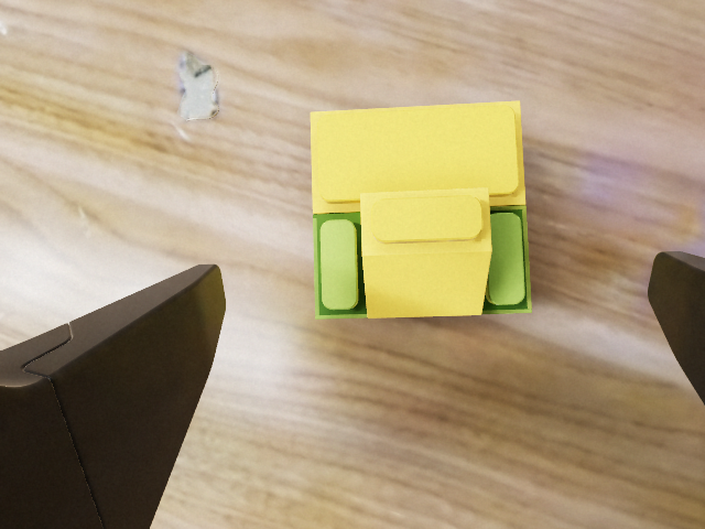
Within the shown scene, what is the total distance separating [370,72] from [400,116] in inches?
2.58

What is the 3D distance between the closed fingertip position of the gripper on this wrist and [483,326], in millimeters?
105

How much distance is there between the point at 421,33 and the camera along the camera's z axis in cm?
21.9

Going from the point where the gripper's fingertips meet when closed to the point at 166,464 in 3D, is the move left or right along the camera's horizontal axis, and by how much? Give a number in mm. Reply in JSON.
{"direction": "left", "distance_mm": 46}

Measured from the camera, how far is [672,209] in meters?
0.21

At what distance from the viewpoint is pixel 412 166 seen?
16.2 centimetres

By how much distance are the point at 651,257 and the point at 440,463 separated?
0.364ft

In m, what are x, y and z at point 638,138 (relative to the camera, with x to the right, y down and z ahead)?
(0.109, -0.048, 0.210)

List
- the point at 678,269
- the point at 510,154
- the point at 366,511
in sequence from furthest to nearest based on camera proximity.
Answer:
the point at 366,511 > the point at 510,154 > the point at 678,269

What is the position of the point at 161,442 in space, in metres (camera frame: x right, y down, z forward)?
(-0.030, 0.028, 0.087)

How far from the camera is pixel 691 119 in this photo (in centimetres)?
21.0

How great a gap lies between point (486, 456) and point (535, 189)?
0.10 m

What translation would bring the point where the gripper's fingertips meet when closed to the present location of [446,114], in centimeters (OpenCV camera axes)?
(1.2, -4.8, 5.0)

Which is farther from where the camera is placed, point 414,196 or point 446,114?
point 446,114

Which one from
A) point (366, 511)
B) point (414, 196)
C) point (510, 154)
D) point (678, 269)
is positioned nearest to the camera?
point (678, 269)

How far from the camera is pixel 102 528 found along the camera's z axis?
73 millimetres

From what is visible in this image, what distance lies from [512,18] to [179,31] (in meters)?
0.14

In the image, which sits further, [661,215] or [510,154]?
[661,215]

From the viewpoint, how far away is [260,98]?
22.2 cm

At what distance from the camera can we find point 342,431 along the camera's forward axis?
0.21m

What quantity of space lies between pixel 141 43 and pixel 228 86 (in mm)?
42

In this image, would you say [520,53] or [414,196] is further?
[520,53]

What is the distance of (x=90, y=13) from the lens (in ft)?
0.75

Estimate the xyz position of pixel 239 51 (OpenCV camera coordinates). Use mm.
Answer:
(-46, -87, 224)

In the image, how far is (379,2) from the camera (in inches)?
8.71

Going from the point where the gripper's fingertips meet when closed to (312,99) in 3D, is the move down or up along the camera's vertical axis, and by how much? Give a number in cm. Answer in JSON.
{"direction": "up", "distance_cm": 7.0}

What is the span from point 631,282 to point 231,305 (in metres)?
0.15
